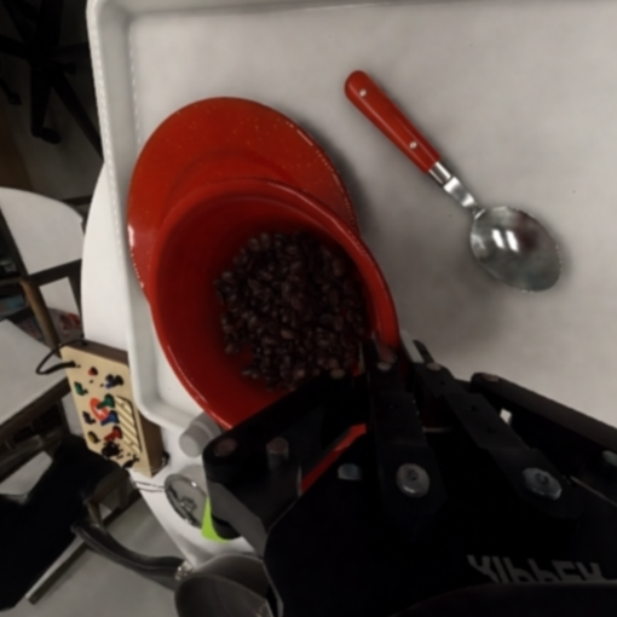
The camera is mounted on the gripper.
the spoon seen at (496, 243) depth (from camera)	8.4 in
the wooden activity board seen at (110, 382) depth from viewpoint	16.6 in
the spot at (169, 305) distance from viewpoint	8.4 in
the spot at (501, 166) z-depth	8.0 in
